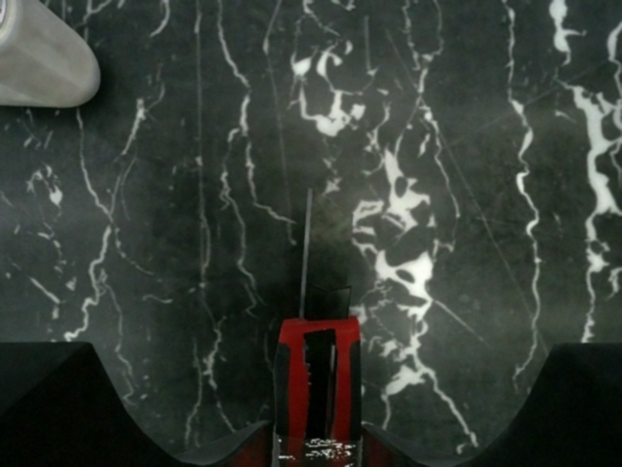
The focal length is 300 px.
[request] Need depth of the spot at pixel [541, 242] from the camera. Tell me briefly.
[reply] Roughly 14.8 cm from the viewpoint.
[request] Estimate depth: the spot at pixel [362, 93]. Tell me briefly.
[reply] 14.6 cm or so.
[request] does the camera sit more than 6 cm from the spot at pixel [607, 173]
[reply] Yes
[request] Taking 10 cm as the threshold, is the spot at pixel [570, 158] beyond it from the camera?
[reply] Yes
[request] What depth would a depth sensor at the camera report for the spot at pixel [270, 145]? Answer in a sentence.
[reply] It's about 14.5 cm away.
